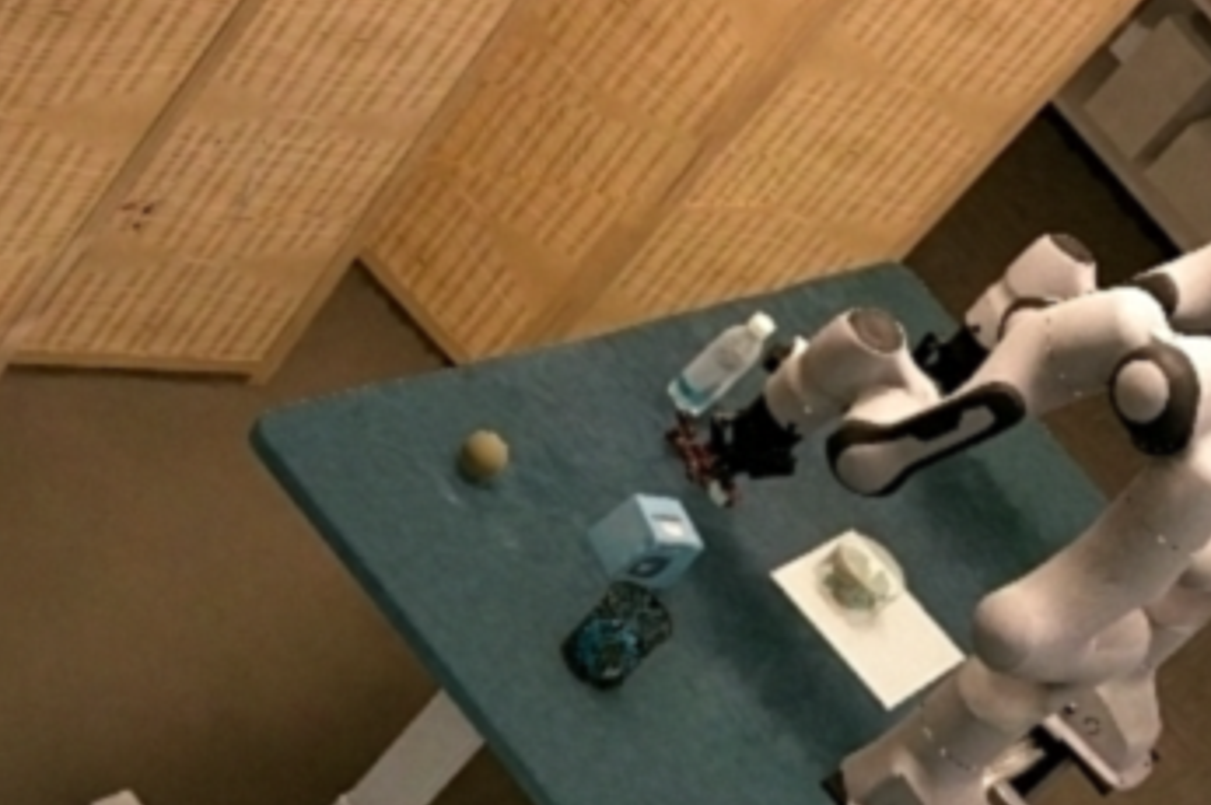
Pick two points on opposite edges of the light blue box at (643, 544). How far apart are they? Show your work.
Physical size ≈ 11.9 cm
Opposite edges: (606, 573), (685, 514)
Apparent size = √((685 - 606)² + (573 - 514)²) = 99 px
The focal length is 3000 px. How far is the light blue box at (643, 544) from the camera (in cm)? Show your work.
Distance from the camera = focal length · physical size / apparent size = 3000 · 11.9 / 99 = 360.6 cm
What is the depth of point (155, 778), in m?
3.98
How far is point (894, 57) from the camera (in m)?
4.65
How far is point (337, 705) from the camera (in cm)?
429.9
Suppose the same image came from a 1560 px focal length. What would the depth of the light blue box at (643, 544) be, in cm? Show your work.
Distance from the camera = focal length · physical size / apparent size = 1560 · 11.9 / 99 = 187.5 cm
